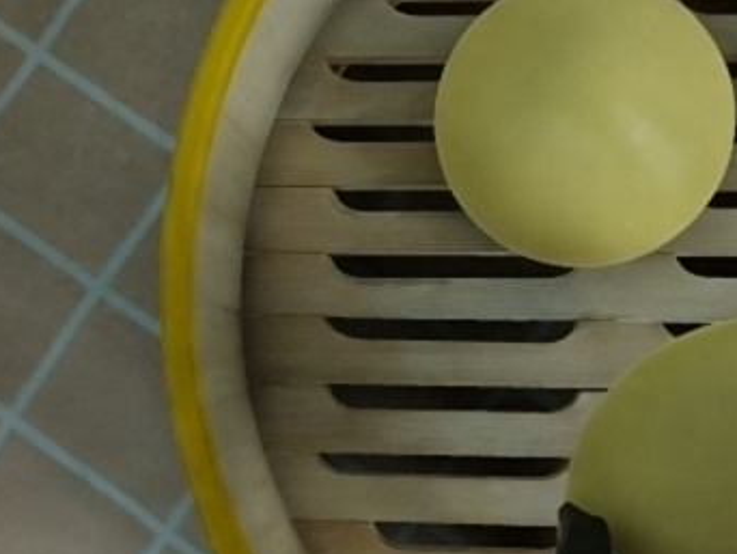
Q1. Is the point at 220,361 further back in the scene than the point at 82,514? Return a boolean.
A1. False

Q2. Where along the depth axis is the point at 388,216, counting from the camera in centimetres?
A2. About 17.2 centimeters.

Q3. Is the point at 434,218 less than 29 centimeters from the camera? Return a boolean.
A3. True

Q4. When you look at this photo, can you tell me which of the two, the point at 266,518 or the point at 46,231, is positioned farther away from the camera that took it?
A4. The point at 46,231.

